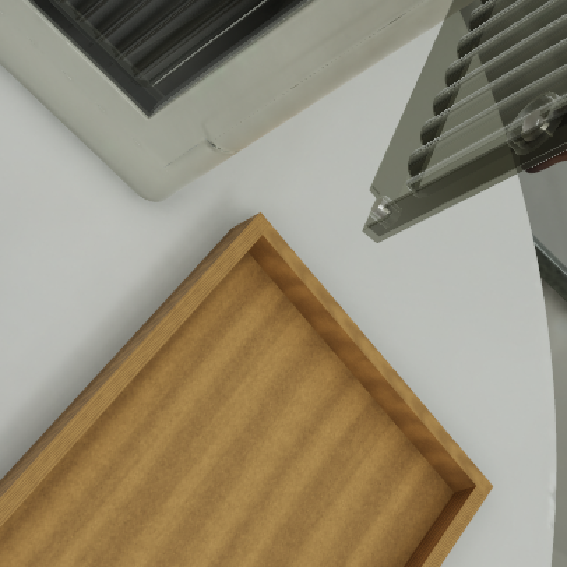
Which of pixel (x=358, y=99) and pixel (x=552, y=330) is the camera farther from? pixel (x=552, y=330)
Calculate the distance from pixel (x=513, y=475) to pixel (x=415, y=520). 8.1 cm
Between pixel (x=49, y=450) and pixel (x=415, y=520), which is at greater depth? pixel (x=415, y=520)
how far away is pixel (x=81, y=158) from the camera in this shot 82.8 cm
Straight-line distance, pixel (x=358, y=99) to pixel (x=552, y=330)? 42.4 cm
Based on this photo, what's the distance between pixel (x=49, y=450) and pixel (x=43, y=185)? 13.3 cm
Pixel (x=43, y=185): more than 50 cm from the lens or not? True or false? true
